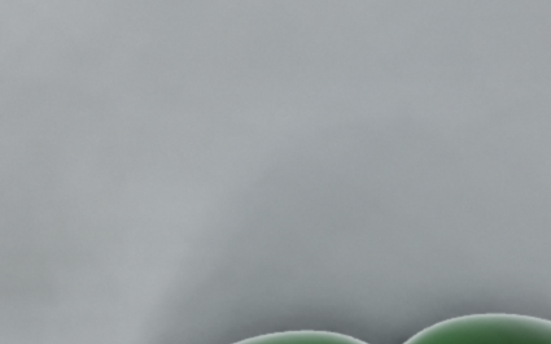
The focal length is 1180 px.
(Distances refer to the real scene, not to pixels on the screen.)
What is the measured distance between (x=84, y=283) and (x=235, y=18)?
0.034m

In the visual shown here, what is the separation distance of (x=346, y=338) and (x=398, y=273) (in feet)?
0.051

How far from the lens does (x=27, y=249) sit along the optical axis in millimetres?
123

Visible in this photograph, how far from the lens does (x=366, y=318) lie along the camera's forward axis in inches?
4.93

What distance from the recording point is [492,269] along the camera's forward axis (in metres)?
0.122

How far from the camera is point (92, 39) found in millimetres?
113

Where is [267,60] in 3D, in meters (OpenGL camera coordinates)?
(-0.001, 0.011, -0.113)

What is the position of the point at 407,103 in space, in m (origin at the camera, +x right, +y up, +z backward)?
(0.013, 0.007, -0.114)

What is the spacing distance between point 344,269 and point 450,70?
0.080ft

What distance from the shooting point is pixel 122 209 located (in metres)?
0.121

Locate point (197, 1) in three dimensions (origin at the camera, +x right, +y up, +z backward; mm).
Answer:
(-7, 16, -111)

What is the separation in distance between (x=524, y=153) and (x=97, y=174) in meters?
0.043

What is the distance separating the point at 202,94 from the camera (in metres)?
0.115

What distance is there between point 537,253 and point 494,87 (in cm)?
1.9

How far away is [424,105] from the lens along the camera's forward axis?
11.4 cm

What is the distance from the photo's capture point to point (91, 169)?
0.119 meters

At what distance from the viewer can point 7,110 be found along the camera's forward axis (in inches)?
4.58
